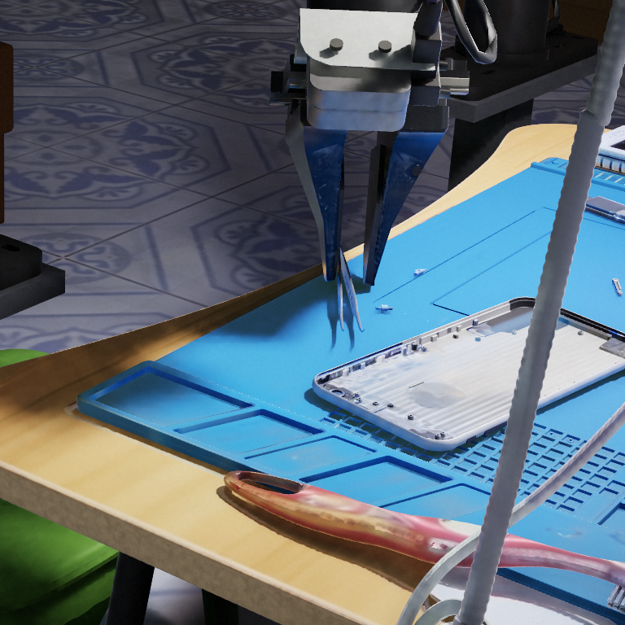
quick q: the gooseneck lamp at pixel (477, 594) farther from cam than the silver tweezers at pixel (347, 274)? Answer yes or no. no
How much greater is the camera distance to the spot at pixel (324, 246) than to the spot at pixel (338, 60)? 5.1 inches
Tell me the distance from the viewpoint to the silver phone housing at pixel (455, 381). 29.0 inches
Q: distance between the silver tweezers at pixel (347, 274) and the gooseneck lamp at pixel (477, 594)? 12.8 inches
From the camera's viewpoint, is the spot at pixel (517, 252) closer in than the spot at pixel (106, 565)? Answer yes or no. yes
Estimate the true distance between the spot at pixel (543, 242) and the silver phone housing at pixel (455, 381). 7.7 inches
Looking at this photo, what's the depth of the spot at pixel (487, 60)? 31.2 inches
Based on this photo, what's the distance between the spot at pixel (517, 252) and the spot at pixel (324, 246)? 5.1 inches
